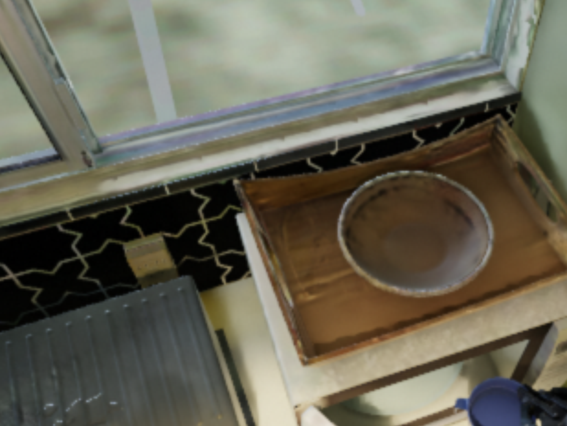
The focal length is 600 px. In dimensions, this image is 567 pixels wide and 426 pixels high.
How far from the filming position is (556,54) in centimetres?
104.4

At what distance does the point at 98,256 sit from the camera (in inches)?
46.72

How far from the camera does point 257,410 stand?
116.8 centimetres

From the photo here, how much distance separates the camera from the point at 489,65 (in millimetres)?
1250

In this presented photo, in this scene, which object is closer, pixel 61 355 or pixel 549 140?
pixel 61 355

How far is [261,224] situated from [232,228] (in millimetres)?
221

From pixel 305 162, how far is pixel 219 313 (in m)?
0.385

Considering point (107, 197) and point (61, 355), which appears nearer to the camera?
point (61, 355)

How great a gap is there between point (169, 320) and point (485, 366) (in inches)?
22.89

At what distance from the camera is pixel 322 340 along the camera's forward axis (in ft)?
2.962

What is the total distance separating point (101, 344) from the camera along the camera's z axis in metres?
1.009

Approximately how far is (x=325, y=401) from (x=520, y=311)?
0.339 m

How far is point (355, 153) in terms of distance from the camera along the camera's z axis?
1.183 metres

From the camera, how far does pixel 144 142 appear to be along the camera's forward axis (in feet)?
3.854

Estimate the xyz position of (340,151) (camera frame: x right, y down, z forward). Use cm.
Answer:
(11.3, -11.4, 116.8)

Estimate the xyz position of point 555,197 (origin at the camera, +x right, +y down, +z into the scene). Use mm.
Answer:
(456, -30, 957)

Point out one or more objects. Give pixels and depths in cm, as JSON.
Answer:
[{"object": "blue cup", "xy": [489, 412], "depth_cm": 86.6}, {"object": "round brown dish", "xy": [402, 239], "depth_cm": 99.5}, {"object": "toaster oven", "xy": [129, 417], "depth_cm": 92.3}]
